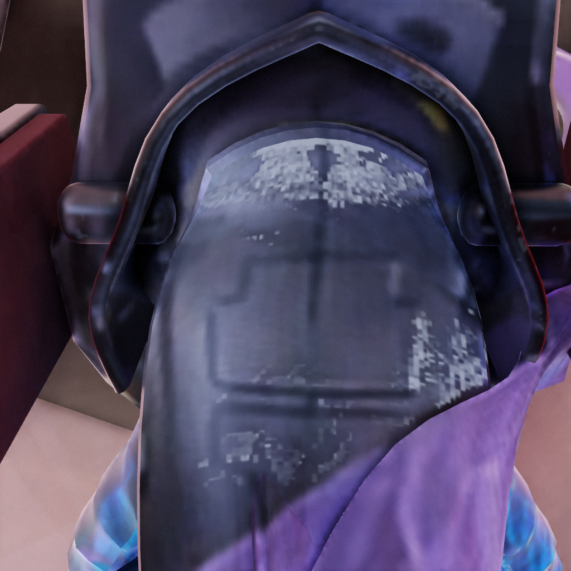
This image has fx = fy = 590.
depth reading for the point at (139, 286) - 6.5 cm
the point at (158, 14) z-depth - 5.1 cm
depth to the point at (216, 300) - 5.4 cm
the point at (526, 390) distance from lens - 5.3 cm
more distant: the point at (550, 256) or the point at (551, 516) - the point at (551, 516)
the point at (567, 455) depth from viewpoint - 13.5 cm
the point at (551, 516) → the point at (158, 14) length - 13.1 cm
